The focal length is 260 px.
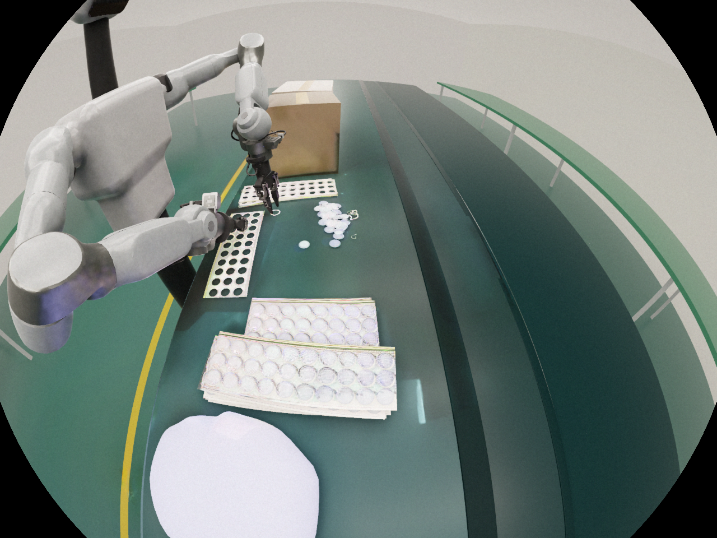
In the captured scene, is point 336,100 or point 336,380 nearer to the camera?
point 336,380

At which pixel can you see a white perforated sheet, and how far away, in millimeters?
(316, 190), 919 millimeters

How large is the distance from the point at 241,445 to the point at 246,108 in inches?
29.83

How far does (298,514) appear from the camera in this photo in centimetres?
27.2

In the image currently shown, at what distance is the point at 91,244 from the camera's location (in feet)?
0.699

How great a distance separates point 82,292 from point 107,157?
0.366m

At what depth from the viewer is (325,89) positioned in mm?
1017

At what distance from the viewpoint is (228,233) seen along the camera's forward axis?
0.591 meters

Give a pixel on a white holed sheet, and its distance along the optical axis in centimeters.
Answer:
(247, 277), 63.4 centimeters

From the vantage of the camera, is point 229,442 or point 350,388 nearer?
point 229,442

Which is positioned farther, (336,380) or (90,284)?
(336,380)

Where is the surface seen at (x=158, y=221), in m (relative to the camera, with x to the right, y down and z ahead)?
(-0.320, -0.076, 0.332)

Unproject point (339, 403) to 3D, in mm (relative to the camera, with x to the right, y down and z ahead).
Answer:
(-33, 233, 414)

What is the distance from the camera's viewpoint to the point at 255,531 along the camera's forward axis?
22.9 cm

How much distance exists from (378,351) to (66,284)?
494 millimetres

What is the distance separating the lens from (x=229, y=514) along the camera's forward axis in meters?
0.235

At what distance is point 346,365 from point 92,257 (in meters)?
0.434

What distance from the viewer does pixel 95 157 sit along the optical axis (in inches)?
11.95

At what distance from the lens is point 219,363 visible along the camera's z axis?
1.412ft
